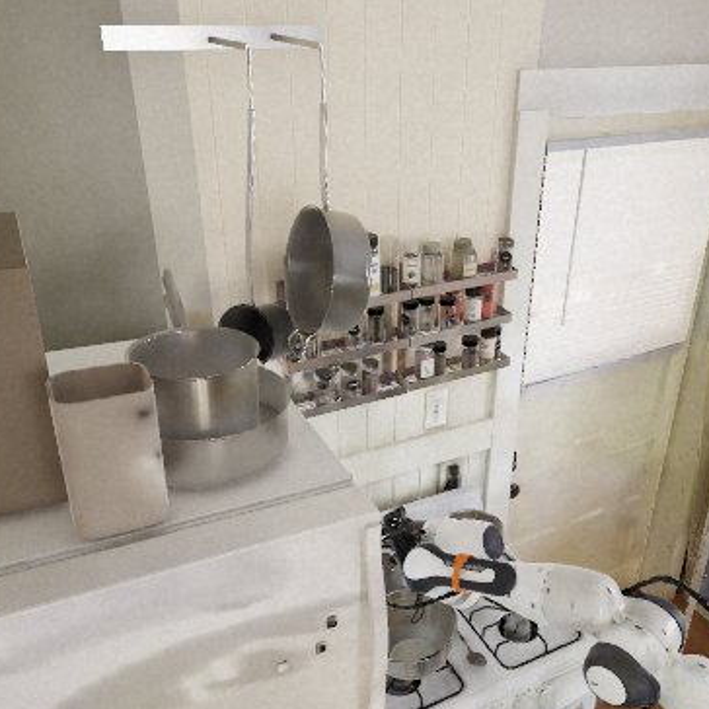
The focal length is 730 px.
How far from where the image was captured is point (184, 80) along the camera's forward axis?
4.705 feet

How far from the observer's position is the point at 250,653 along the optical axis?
100.3 centimetres

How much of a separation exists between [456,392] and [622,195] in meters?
0.761

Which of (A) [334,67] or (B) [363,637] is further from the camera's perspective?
(A) [334,67]

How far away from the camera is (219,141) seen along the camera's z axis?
1.504 m

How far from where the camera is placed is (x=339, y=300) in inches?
52.38

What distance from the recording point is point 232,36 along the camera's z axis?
142.9cm

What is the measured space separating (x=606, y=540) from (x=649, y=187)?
1.449 meters

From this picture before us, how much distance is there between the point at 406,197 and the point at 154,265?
0.588m

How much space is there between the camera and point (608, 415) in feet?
8.394

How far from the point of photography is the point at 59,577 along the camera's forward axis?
88.5 cm

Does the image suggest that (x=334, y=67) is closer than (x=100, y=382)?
No

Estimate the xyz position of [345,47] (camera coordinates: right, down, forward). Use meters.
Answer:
(-0.015, -0.624, 1.533)

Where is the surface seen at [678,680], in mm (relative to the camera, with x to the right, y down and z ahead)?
(502, 505, 1082)

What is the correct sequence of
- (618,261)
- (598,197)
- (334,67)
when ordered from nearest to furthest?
(334,67) → (598,197) → (618,261)

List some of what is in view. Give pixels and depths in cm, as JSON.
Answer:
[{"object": "saucepan", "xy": [248, 318], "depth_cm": 156.6}]

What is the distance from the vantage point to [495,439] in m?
2.148

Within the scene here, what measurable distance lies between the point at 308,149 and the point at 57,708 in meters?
1.131
